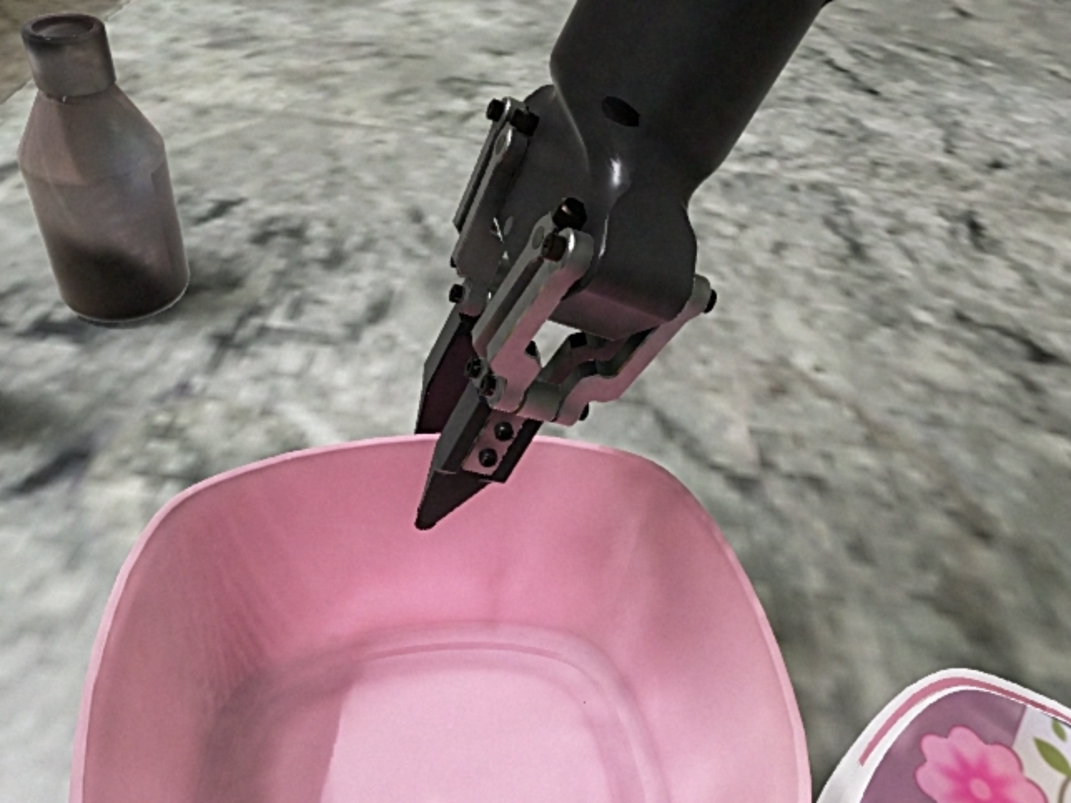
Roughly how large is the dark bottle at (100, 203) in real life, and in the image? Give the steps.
Real size: about 11.5 cm
Opposite edges: (79, 94), (124, 322)
Apparent size = sqrt((124 - 79)^2 + (322 - 94)^2) = 232 px
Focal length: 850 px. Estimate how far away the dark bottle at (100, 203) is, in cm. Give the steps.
Depth = focal length * real size / apparent size = 850 * 11.5 / 232 = 42.1 cm
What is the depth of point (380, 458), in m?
0.266
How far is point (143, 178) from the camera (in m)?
0.405
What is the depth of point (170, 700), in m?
0.249
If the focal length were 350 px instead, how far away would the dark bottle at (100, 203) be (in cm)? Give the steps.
Depth = focal length * real size / apparent size = 350 * 11.5 / 232 = 17.3 cm
